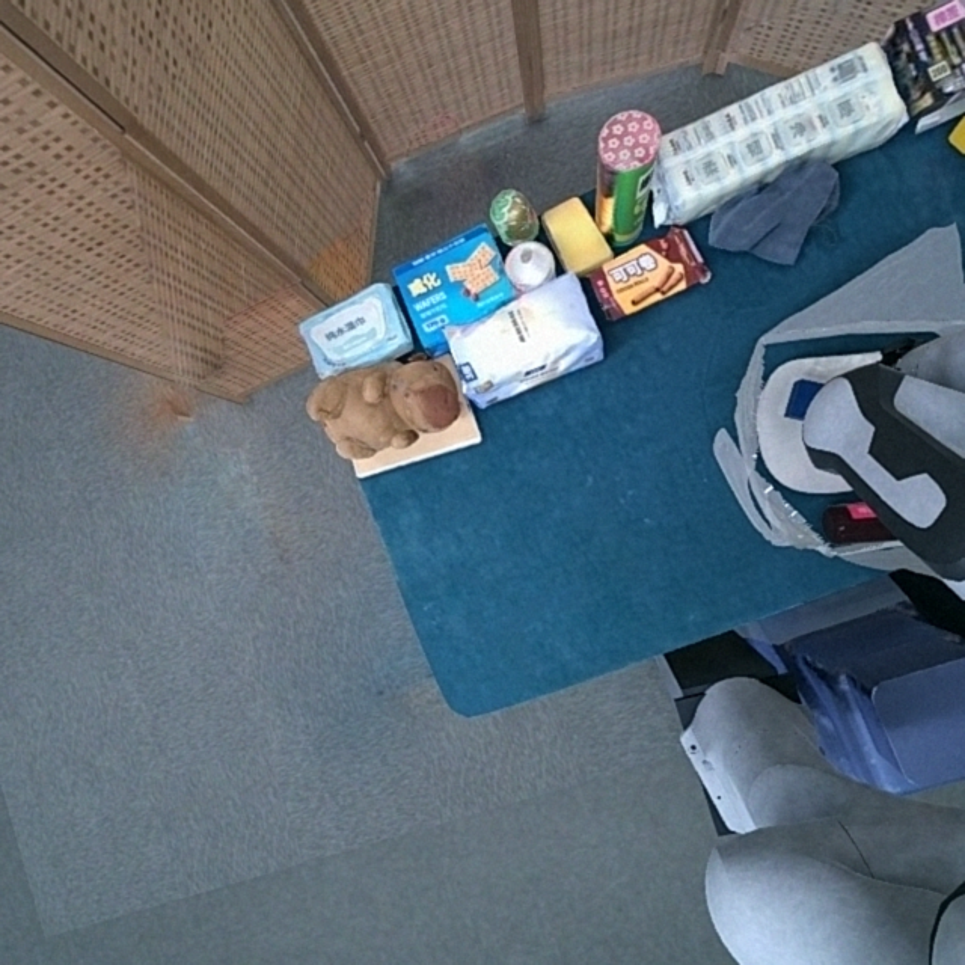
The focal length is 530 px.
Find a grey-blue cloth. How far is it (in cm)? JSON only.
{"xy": [741, 220], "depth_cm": 79.0}
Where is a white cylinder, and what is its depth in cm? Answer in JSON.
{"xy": [534, 272], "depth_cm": 79.5}
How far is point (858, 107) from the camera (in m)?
0.73
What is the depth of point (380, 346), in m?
0.85
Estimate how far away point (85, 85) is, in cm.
71.3
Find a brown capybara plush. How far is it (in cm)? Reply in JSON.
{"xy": [398, 397], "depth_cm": 78.2}
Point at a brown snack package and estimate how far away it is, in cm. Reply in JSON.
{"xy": [631, 290], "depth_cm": 80.8}
